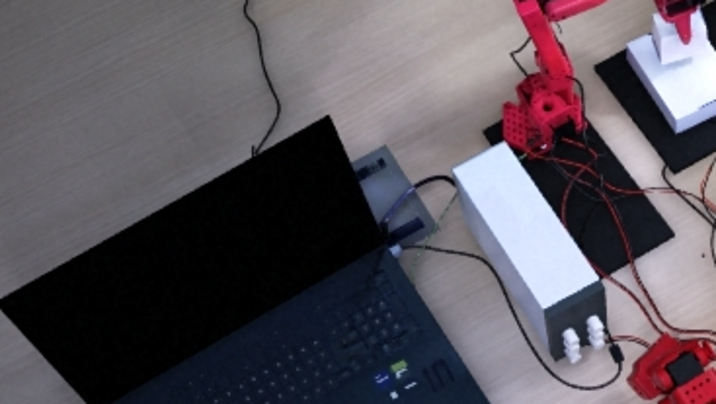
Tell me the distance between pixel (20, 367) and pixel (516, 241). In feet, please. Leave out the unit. 2
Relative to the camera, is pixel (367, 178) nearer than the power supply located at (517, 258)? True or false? false
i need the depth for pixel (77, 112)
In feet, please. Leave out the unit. 6
